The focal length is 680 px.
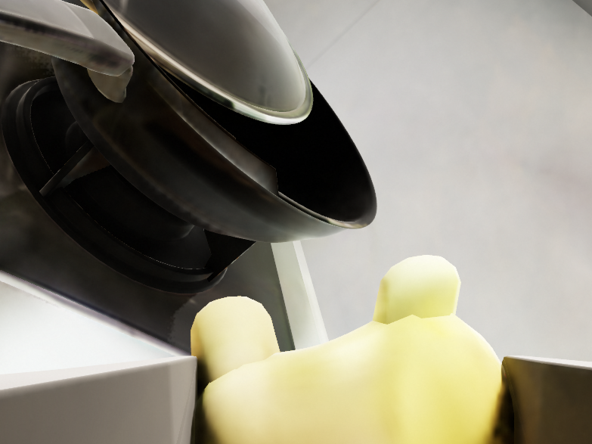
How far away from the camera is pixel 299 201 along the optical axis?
0.59m

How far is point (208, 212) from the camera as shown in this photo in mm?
435

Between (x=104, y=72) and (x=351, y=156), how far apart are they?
0.32m

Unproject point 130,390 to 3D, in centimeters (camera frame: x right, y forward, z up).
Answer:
(-1.5, 6.2, -1.5)

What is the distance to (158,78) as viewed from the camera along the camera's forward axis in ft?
1.19

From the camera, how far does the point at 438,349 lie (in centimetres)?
8.2

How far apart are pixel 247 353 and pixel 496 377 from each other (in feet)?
0.10

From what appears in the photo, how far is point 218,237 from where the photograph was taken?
1.812ft

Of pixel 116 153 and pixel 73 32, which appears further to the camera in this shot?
pixel 116 153

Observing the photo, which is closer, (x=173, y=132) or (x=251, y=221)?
(x=173, y=132)

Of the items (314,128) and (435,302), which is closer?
(435,302)

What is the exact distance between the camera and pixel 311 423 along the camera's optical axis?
0.08m

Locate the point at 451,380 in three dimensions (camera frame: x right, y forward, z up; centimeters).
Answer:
(1.9, 8.1, -1.9)

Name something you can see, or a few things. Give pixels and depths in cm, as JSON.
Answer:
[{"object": "stove pan support", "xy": [80, 168], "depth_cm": 47.1}]

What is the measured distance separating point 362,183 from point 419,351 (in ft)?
1.66

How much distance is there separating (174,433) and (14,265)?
0.37m

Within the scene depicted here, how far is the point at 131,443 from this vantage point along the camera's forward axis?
0.204 ft

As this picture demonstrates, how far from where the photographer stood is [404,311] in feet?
0.29
